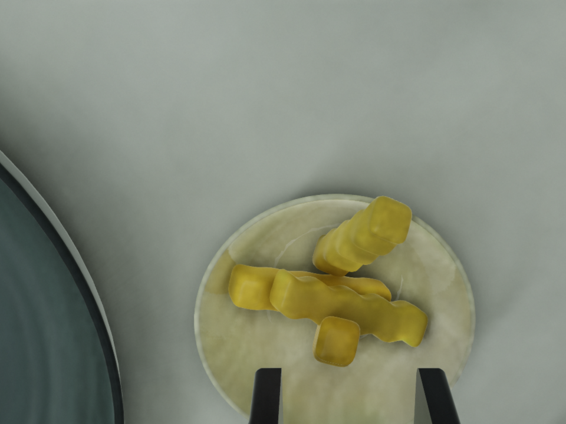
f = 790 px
distance between the toy fry @ 335,332 and point 358,75 - 8.1 cm.
measured depth of the toy fry @ 335,332 - 21.6 cm.
sensor-to-point 141,217 distance - 26.2 cm.
